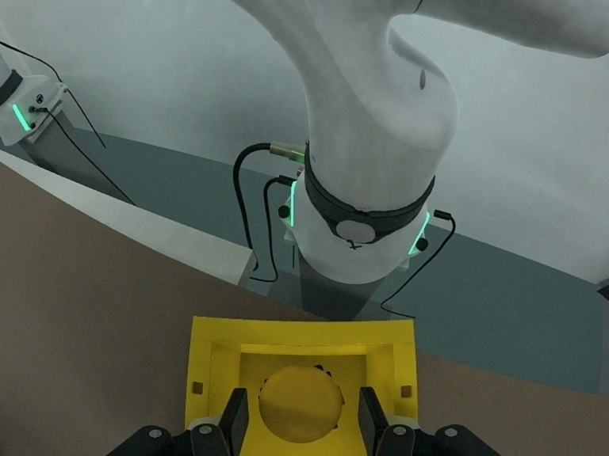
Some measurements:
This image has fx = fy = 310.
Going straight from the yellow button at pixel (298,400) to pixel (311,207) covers 19.7 centimetres.
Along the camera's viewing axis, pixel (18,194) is 27.7 centimetres out.
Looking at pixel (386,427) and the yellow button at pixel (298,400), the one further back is the yellow button at pixel (298,400).
